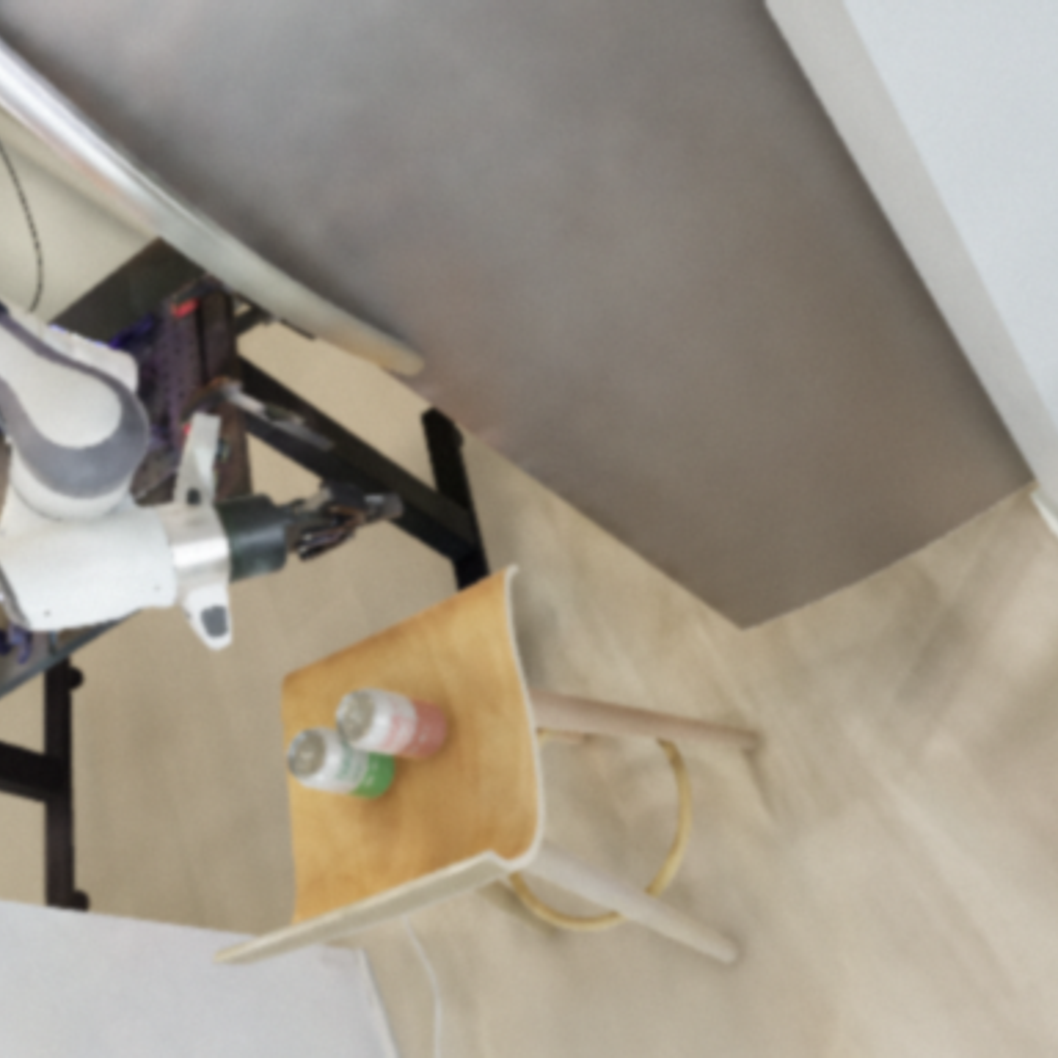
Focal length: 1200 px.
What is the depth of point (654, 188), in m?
1.026
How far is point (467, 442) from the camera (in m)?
2.341
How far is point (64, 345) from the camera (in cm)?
154.3
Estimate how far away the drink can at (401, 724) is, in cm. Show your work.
Actual size ≈ 12.4 cm
Endpoints: (336, 714), (446, 731)
Size in pixels = √((446 - 336)² + (731 - 714)²) = 111 px
Distance = focal length · actual size / size in pixels = 1200 · 12.4 / 111 = 134.1 cm
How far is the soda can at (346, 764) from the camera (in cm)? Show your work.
Actual size ≈ 12.3 cm
Endpoints: (289, 750), (393, 776)
Size in pixels = √((393 - 289)² + (776 - 750)²) = 107 px
Distance = focal length · actual size / size in pixels = 1200 · 12.3 / 107 = 137.9 cm
